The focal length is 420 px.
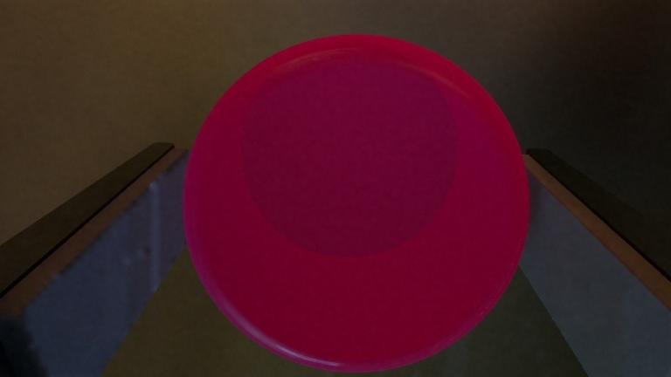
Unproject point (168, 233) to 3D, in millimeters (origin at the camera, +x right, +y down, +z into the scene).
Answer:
(-30, 8, 75)

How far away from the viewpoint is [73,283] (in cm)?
4.9

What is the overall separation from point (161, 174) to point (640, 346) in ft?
0.233

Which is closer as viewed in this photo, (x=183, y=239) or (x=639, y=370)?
(x=639, y=370)

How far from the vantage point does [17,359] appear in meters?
0.044

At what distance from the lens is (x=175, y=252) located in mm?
79

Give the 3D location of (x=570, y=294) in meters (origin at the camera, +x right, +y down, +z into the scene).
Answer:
(0.034, 0.015, 0.060)

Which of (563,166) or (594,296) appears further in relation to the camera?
(563,166)

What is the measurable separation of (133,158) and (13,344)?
0.041 m

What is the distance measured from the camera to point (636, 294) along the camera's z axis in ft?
0.153

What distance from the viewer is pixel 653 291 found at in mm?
44

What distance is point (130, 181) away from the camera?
6.8cm

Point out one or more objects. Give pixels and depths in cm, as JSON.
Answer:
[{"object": "pink plastic cup", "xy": [287, 197], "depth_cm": 6.6}]

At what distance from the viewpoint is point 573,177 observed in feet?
0.231

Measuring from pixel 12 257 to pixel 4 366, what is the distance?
0.47 inches

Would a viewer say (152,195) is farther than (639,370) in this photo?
Yes

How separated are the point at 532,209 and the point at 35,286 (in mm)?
72

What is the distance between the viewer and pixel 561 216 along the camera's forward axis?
0.063m
